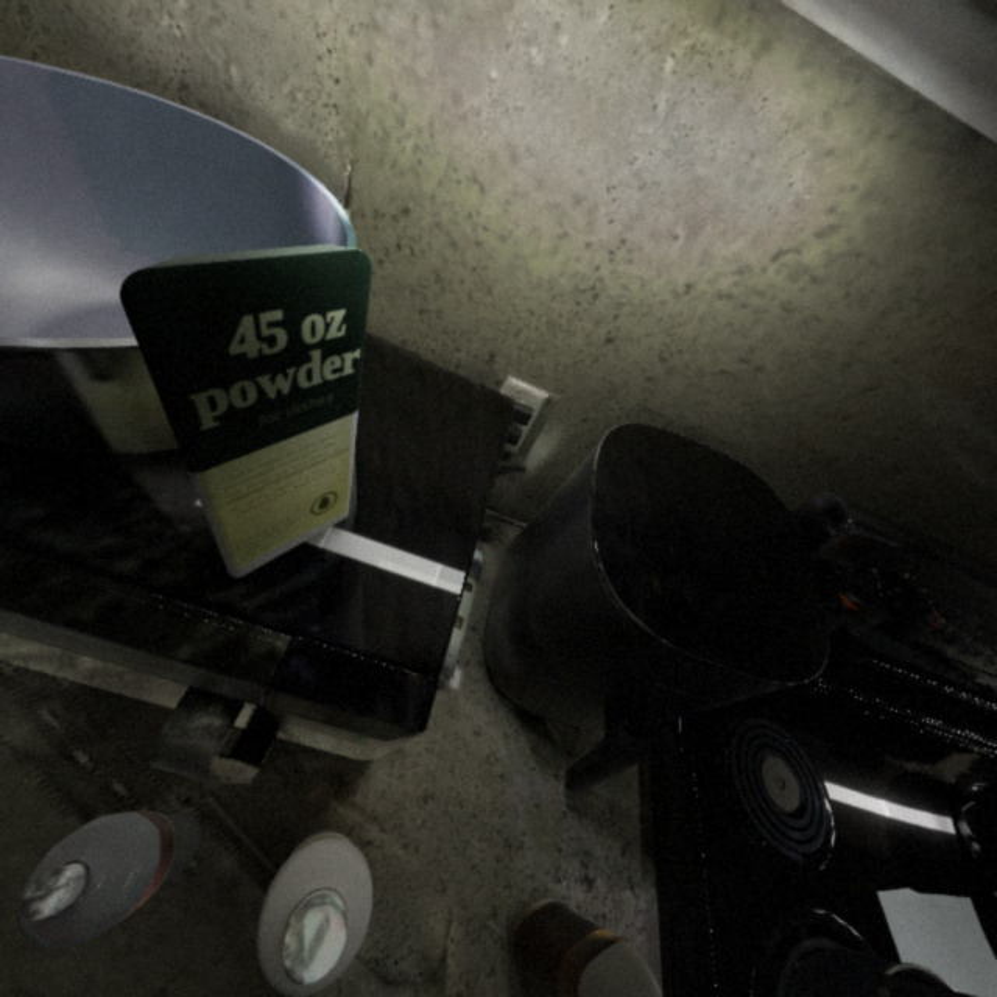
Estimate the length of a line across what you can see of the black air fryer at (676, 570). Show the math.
Physical size ≈ 39.7 cm
Edge pixels: (484, 666), (791, 514)
Apparent size = √((791 − 484)² + (666 − 514)²) = 343 px
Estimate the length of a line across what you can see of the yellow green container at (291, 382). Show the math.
Physical size ≈ 7.6 cm
Edge pixels: (173, 429), (364, 354)
Apparent size = √((364 − 173)² + (429 − 354)²) = 205 px
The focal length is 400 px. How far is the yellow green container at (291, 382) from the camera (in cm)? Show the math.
Distance from the camera = focal length × physical size / apparent size = 400 × 7.6 / 205 = 14.8 cm
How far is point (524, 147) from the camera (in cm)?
31.7
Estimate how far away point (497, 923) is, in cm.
39.9
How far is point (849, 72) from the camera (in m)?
0.26
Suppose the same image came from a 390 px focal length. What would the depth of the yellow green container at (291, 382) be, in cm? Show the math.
Distance from the camera = focal length × physical size / apparent size = 390 × 7.6 / 205 = 14.5 cm
